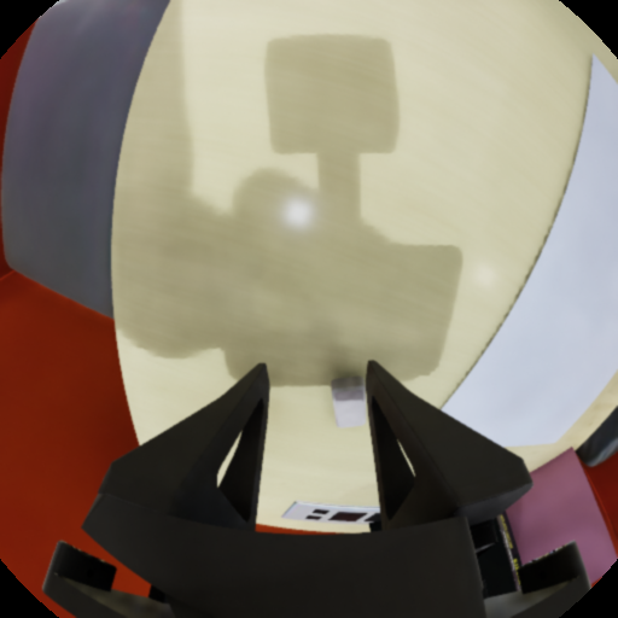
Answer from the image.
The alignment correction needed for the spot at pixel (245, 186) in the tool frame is 28 mm left and 73 mm up.
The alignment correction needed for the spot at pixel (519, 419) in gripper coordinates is 165 mm right and 77 mm down.
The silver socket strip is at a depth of 231 mm.
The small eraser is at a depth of 136 mm.
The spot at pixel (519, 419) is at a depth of 161 mm.
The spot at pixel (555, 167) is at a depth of 79 mm.
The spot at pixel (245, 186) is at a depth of 94 mm.
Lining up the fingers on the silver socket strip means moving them 9 mm left and 213 mm down.
